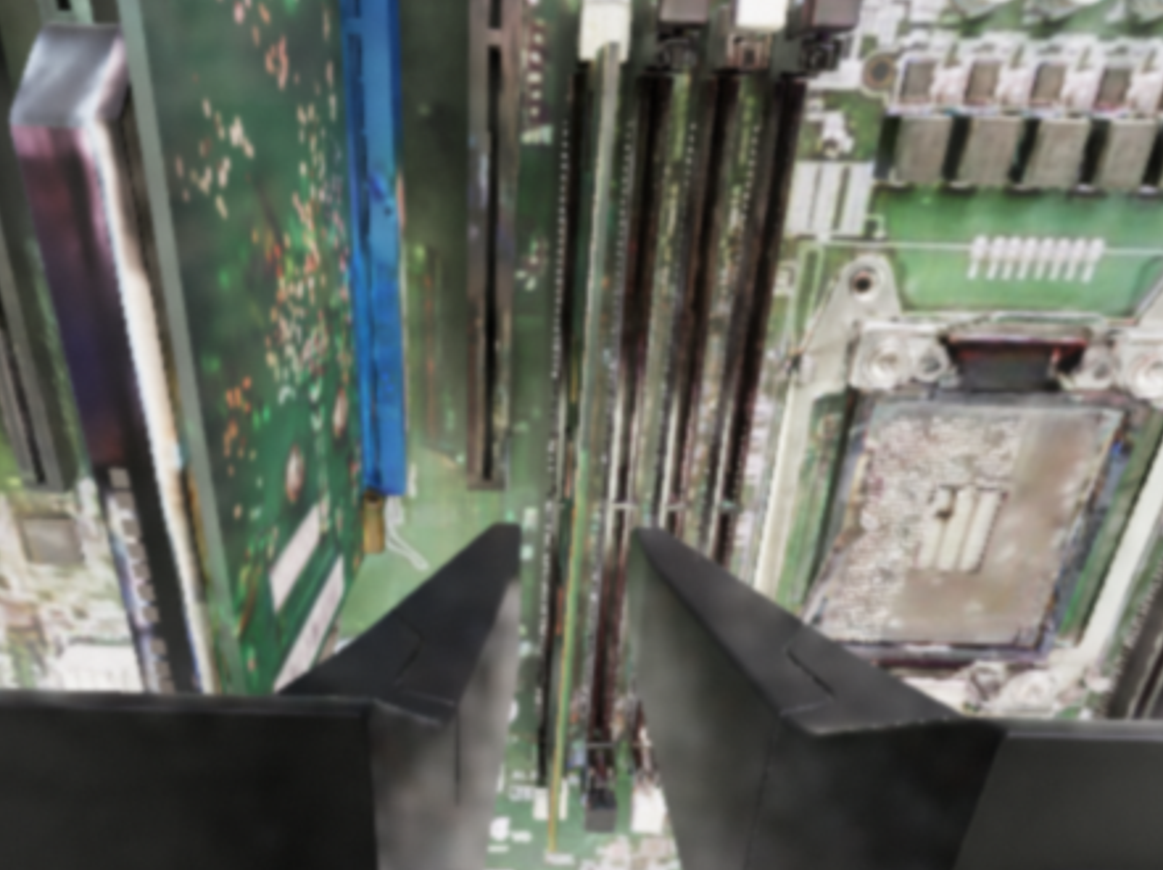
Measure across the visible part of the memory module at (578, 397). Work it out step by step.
True size ≈ 13.1 cm
Endpoints: (548, 817), (604, 42)
Apparent size = √((604 − 548)² + (817 − 42)²) = 777 px
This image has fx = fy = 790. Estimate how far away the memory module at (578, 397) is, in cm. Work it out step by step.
Depth = focal length × true size / apparent size = 790 × 13.1 / 777 = 13.3 cm
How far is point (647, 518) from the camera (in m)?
0.158
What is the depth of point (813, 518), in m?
0.157
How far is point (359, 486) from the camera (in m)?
0.138
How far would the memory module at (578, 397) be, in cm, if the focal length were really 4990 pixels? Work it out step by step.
Depth = focal length × true size / apparent size = 4990 × 13.1 / 777 = 84.1 cm
